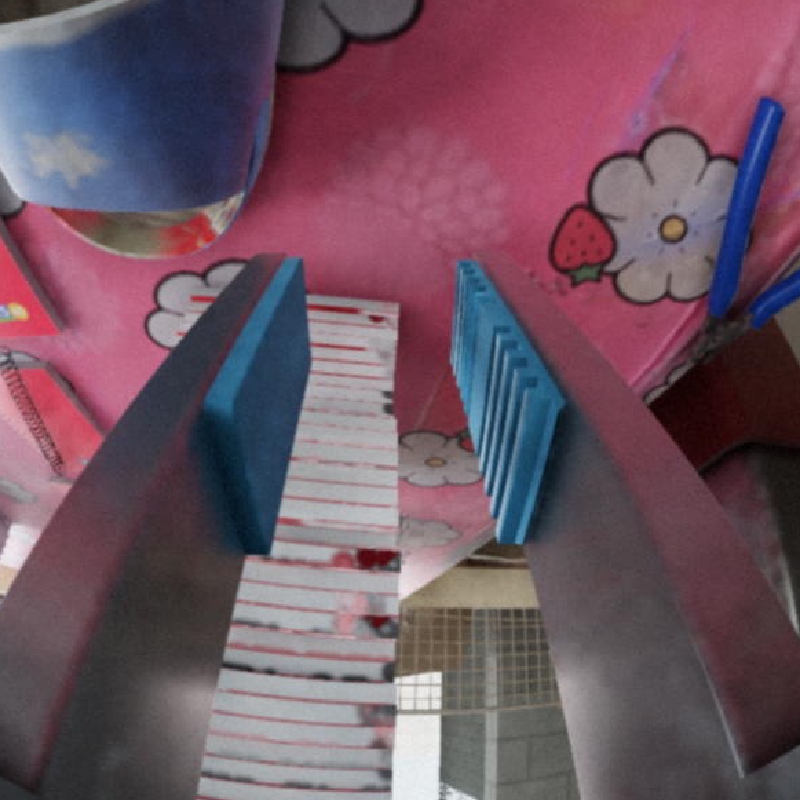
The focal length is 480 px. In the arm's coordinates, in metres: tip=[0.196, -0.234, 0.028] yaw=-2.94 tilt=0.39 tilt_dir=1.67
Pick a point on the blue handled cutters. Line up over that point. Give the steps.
Blue handled cutters: pixel (716, 332)
Where the gripper would land: (386, 144)
Offset right in the image ≈ 0.145 m
Offset up in the image ≈ -0.063 m
Image right, in the arm's axes = (cos(yaw), sin(yaw)) = (cos(-2.94), sin(-2.94)) = (-0.980, -0.200)
Image up, in the arm's axes = (-sin(yaw), cos(yaw)) = (0.200, -0.980)
Move = offset right × image right + offset up × image up = 0.145 × (-0.980, -0.200) + (-0.063) × (0.200, -0.980) = (-0.155, 0.033) m
Goal = tip + move = (0.196, -0.234) + (-0.155, 0.033) = (0.041, -0.201) m
Length of the move = √((-0.155)² + 0.033²) = 0.158 m
Lined up before moving (within 0.02 m)? 0.158 ≥ 0.02, so no
